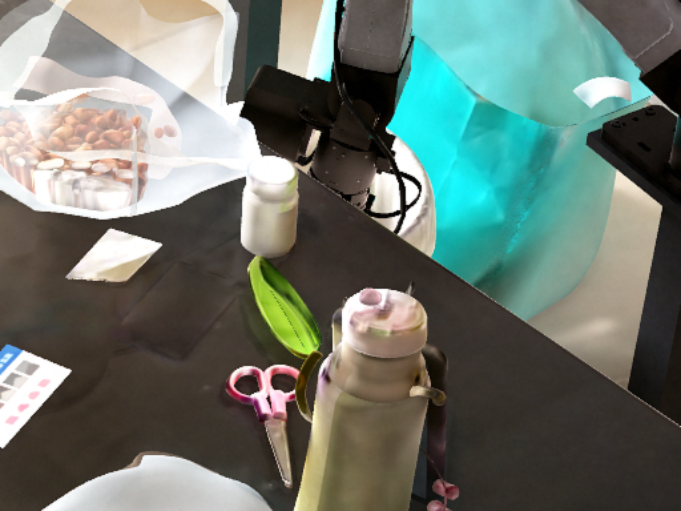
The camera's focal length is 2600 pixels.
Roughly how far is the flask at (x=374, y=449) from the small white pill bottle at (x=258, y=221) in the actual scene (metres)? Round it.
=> 0.4 m
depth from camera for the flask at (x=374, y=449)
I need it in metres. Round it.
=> 1.6 m
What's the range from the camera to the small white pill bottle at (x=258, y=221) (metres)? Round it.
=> 1.9 m
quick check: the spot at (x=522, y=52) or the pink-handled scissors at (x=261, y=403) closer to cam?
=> the pink-handled scissors at (x=261, y=403)
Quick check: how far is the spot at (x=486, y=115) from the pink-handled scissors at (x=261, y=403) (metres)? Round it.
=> 0.6 m
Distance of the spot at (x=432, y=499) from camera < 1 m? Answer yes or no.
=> no
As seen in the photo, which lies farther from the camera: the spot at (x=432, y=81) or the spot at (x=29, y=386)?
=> the spot at (x=432, y=81)
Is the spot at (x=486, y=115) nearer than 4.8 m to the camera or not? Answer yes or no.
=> yes
